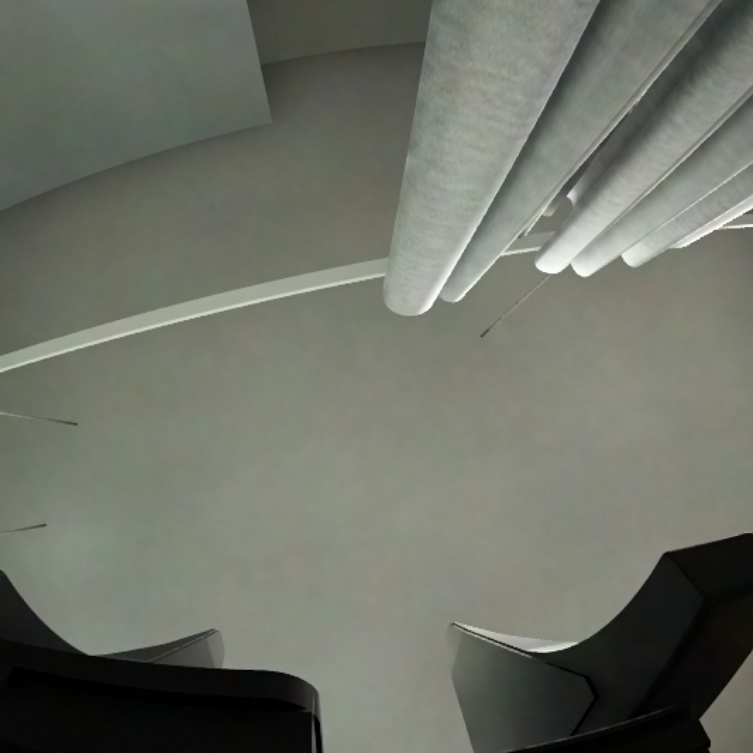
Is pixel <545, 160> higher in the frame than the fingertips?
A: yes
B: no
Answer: A
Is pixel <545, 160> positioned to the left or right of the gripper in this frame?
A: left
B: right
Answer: B
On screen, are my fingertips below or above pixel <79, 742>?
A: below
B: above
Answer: B
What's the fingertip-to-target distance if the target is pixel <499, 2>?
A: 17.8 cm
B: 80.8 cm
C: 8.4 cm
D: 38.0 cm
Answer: D
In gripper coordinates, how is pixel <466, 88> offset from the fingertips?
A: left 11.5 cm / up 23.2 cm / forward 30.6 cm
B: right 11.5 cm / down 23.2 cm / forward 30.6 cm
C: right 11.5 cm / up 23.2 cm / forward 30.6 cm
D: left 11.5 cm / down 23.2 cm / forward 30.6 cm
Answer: C
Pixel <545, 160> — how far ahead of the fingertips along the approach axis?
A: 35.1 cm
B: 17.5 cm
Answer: A
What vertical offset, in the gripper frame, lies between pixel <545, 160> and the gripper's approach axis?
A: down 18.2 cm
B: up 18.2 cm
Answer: B
